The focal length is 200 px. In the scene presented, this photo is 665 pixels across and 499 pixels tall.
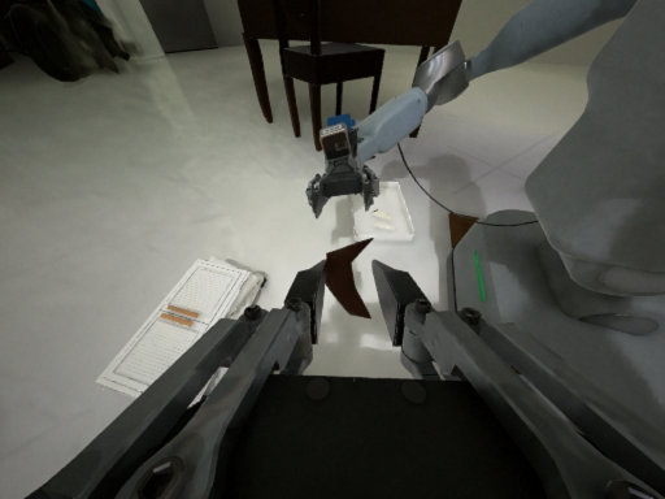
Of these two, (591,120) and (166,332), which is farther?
(166,332)

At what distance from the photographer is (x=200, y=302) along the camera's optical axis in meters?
0.579

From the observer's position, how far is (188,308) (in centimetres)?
56.8

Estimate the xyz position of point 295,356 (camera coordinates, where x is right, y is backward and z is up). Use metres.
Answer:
(-0.013, -0.067, -0.037)

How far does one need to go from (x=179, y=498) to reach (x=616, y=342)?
26.21 inches

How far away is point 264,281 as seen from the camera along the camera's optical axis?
2.368 ft

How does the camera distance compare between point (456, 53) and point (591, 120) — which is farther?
point (456, 53)

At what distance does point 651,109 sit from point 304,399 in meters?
0.420

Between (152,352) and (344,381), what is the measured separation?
685mm

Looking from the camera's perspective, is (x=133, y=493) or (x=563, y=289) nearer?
(x=133, y=493)

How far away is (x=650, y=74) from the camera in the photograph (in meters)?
0.212

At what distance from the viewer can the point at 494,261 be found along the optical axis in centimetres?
50.1

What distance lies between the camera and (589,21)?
0.320 metres

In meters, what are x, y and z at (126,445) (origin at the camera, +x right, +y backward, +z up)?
(-0.028, -0.027, -0.027)

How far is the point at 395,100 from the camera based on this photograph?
0.473 m

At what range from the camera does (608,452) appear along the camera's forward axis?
0.095 ft

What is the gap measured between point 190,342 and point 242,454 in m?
0.635
